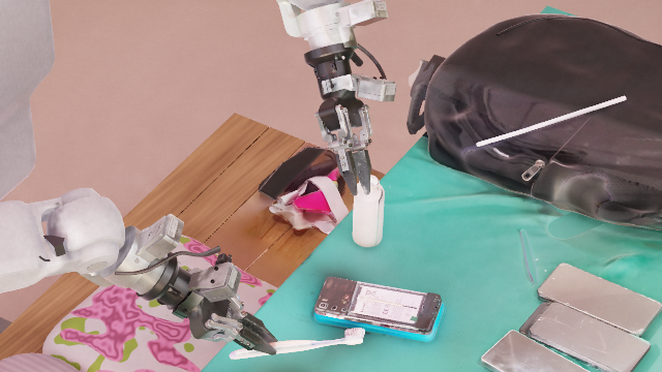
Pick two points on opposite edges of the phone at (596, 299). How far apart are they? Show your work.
Actual size: about 16.4 cm
Endpoints: (546, 278), (652, 322)
Size in pixels = sqrt((652 - 546)^2 + (322 - 278)^2) = 115 px
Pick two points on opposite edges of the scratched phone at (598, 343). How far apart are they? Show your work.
Actual size: about 15.5 cm
Endpoints: (539, 317), (640, 361)
Size in pixels = sqrt((640 - 539)^2 + (361 - 317)^2) = 110 px
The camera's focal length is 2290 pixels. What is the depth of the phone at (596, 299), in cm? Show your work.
Distance = focal length * actual size / size in pixels = 2290 * 16.4 / 115 = 326.6 cm
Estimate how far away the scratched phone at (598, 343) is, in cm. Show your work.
Distance = focal length * actual size / size in pixels = 2290 * 15.5 / 110 = 322.7 cm
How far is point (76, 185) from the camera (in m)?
4.605
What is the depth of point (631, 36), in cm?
357.3
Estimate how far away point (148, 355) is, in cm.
352.2
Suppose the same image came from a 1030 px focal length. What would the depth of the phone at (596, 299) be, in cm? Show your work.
Distance = focal length * actual size / size in pixels = 1030 * 16.4 / 115 = 146.9 cm
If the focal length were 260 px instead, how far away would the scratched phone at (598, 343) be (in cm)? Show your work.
Distance = focal length * actual size / size in pixels = 260 * 15.5 / 110 = 36.6 cm
